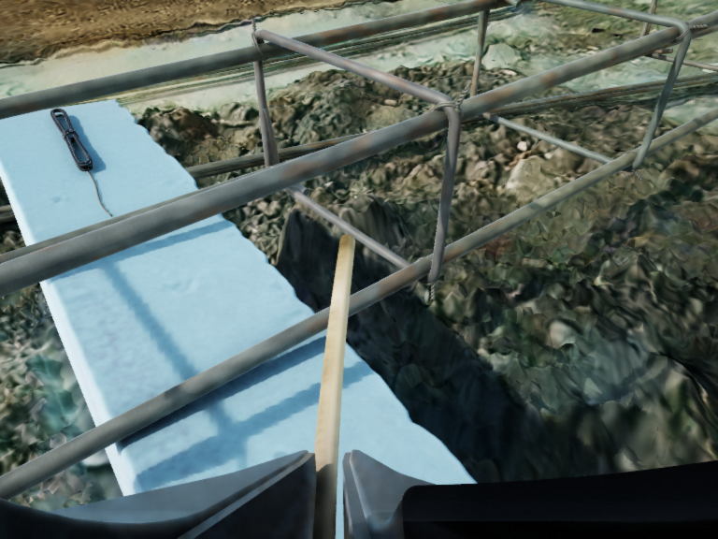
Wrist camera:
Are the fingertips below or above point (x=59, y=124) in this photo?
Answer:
In the photo, the fingertips are below point (x=59, y=124).
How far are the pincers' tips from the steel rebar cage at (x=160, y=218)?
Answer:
The distance from the fingertips to the steel rebar cage at (x=160, y=218) is 9.2 centimetres.
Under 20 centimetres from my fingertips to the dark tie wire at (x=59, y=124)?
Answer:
no
